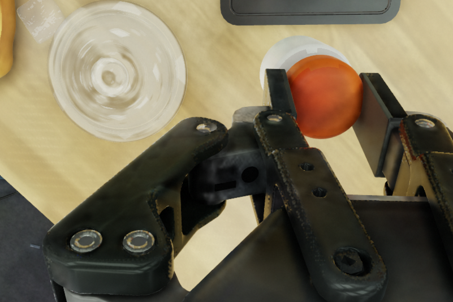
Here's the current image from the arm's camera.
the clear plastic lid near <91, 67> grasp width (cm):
9.9
